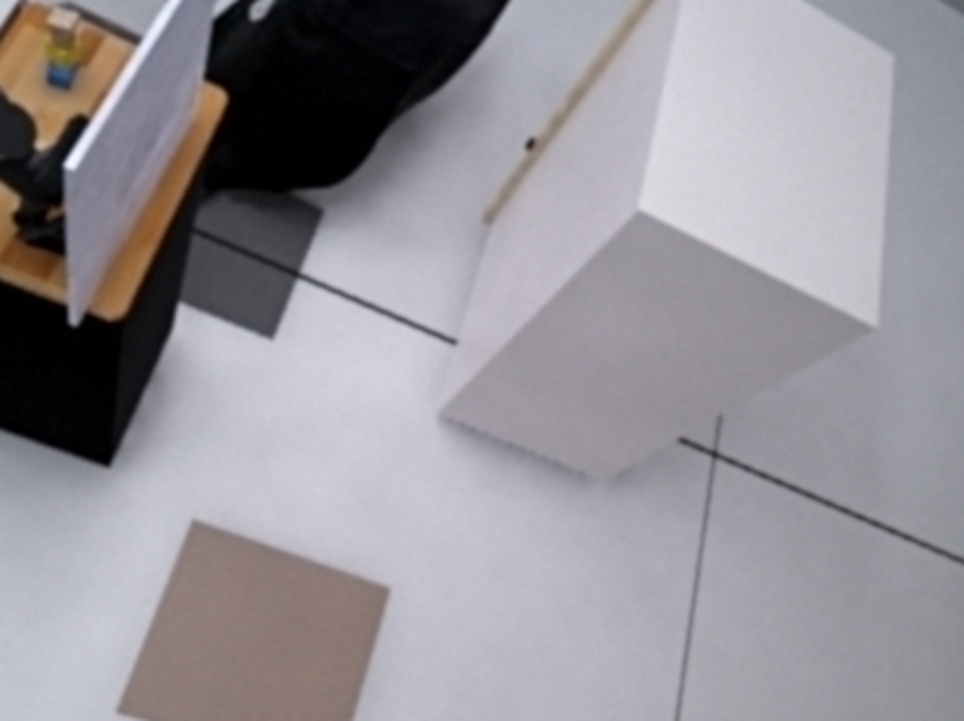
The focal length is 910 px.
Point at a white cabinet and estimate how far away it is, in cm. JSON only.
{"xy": [726, 161], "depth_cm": 143.5}
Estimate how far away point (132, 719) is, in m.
1.699
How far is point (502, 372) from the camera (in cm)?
185.7
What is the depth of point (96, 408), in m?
1.500
